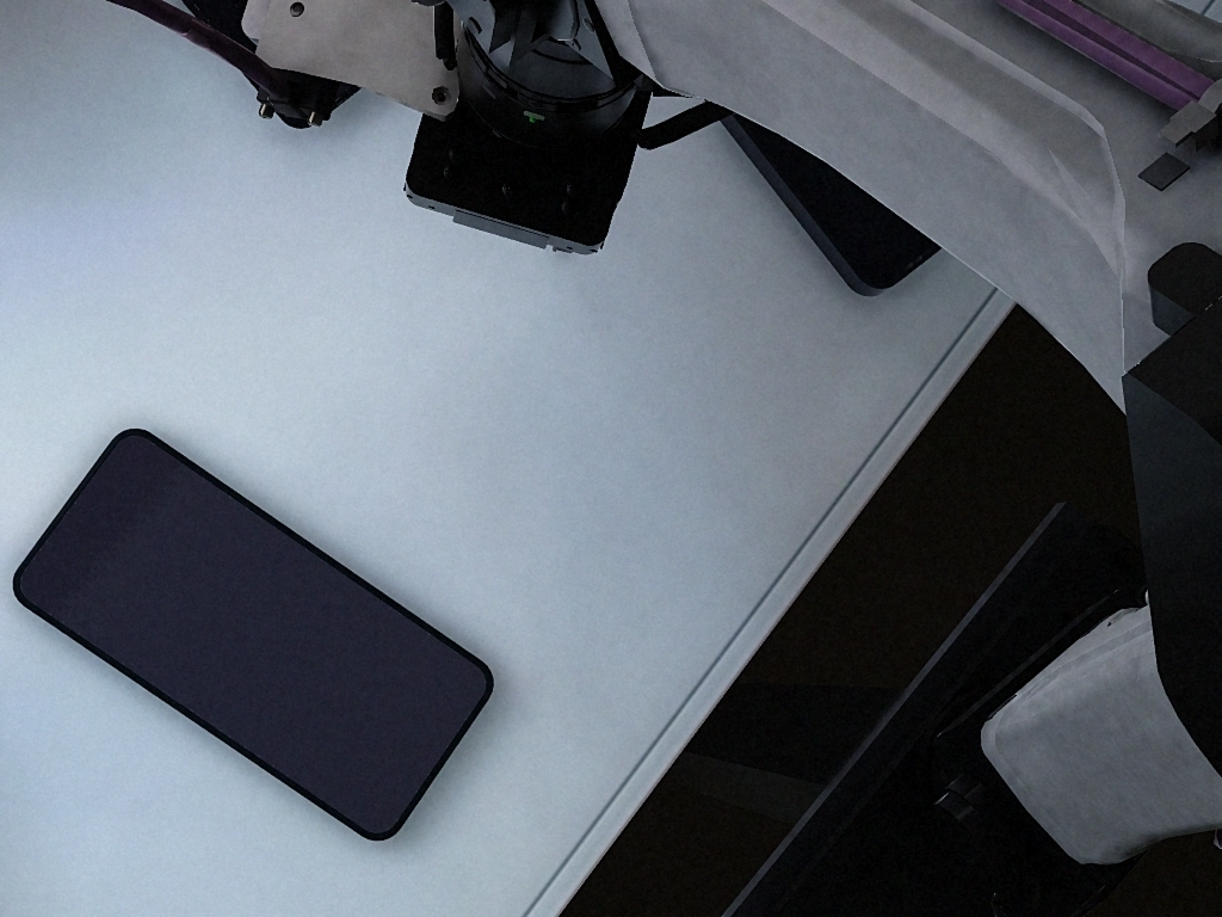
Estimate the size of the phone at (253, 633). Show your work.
True size ≈ 16.6 cm
Opposite edges: (64, 503), (443, 764)
Apparent size = √((443 − 64)² + (764 − 503)²) = 460 px
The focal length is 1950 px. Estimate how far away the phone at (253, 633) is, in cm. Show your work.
Distance from the camera = focal length × true size ÷ apparent size = 1950 × 16.6 ÷ 460 = 70.4 cm
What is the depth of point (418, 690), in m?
0.711
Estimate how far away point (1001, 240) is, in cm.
35.7
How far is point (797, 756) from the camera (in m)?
0.939
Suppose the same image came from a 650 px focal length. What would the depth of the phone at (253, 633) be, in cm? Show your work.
Distance from the camera = focal length × true size ÷ apparent size = 650 × 16.6 ÷ 460 = 23.5 cm
